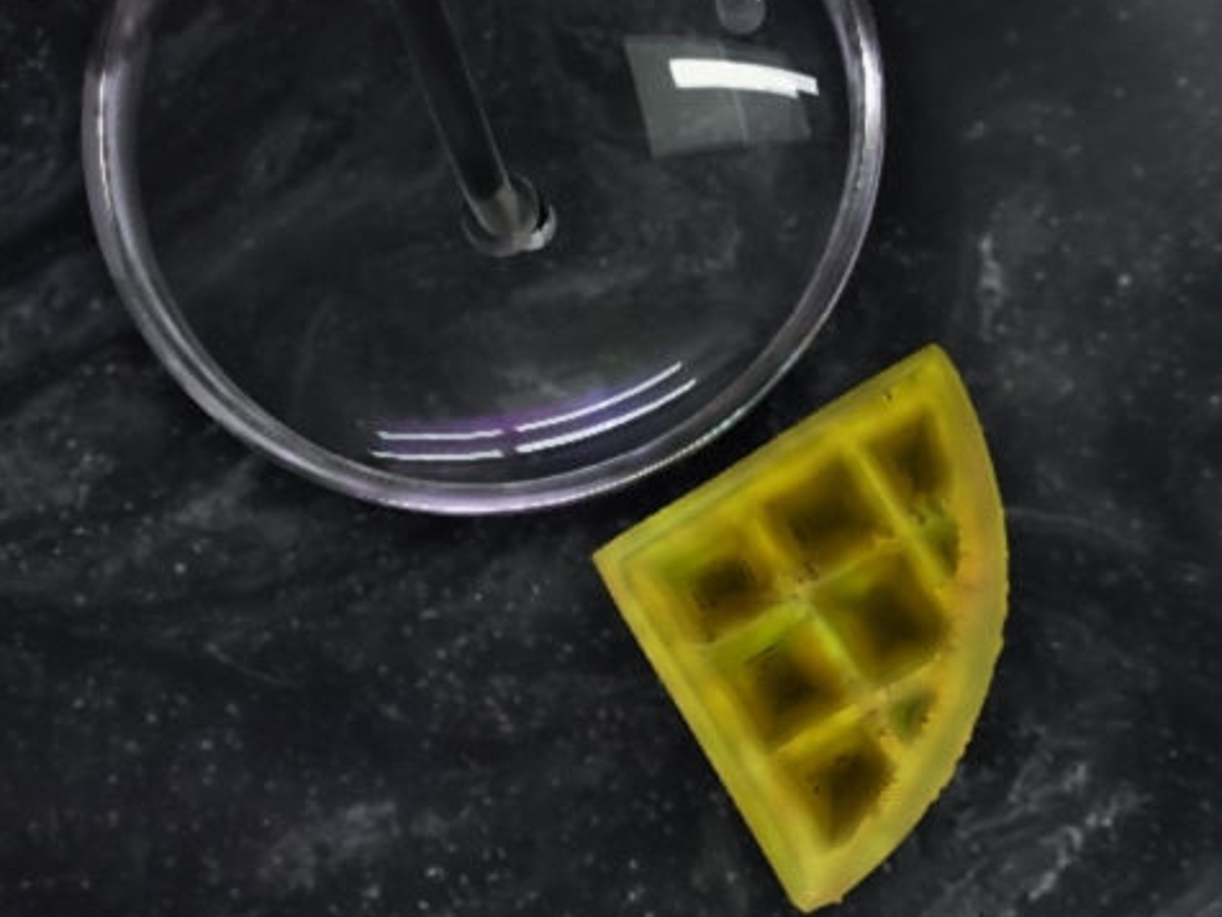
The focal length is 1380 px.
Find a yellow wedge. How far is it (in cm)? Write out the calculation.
Position in the image: (817, 579)
Edges: (762, 446), (954, 771)
Span in pixels = sqrt((954 - 762)^2 + (771 - 446)^2) = 377 px
True span ≈ 7.3 cm
Distance = focal length * true span / span in pixels = 1380 * 7.3 / 377 = 26.7 cm
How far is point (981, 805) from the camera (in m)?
0.29
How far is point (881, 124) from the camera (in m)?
0.29
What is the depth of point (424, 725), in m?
0.29
